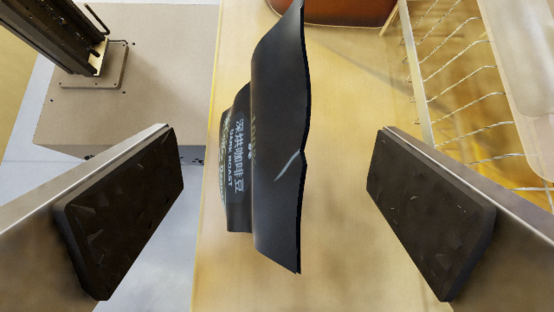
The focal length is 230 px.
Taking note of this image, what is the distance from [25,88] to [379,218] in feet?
5.270

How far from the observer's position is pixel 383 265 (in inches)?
10.83

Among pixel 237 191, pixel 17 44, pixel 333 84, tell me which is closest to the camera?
pixel 237 191

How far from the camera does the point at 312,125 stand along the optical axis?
32.2 centimetres

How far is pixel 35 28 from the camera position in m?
0.520

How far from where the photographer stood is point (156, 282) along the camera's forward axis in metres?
0.889

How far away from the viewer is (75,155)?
807mm

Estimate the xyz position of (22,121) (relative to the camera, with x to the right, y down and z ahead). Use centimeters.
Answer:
(-117.3, -15.7, 105.5)

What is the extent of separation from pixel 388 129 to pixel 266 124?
0.221 ft

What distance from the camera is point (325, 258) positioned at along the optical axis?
27.6 centimetres

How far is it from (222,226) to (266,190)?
19.1 cm

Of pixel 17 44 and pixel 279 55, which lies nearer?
pixel 279 55

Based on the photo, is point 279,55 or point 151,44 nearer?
point 279,55

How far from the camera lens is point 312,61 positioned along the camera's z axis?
35.0cm

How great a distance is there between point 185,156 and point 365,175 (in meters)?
0.694

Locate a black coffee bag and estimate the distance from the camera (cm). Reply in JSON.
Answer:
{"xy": [250, 197], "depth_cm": 16.2}

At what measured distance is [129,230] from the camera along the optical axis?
53 millimetres

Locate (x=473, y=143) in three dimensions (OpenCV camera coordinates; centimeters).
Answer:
(27.4, -1.7, 31.9)
